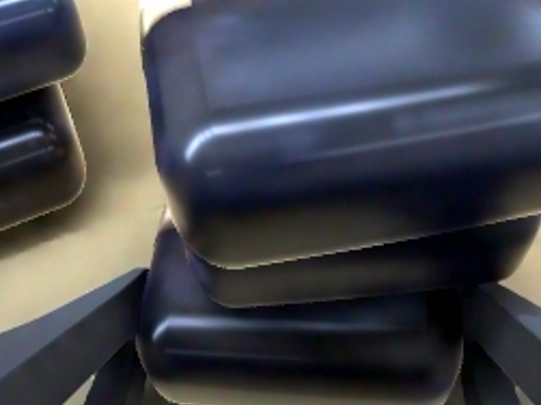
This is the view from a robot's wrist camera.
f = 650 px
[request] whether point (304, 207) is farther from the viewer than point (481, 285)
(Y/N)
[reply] N.
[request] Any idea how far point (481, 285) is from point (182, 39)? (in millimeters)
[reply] 66 mm.
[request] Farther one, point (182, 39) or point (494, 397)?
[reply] Point (494, 397).
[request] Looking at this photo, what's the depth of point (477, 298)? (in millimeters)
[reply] 110 mm.
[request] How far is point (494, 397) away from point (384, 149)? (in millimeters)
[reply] 61 mm.
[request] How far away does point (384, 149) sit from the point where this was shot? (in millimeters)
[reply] 72 mm.
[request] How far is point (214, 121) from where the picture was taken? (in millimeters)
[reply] 72 mm.
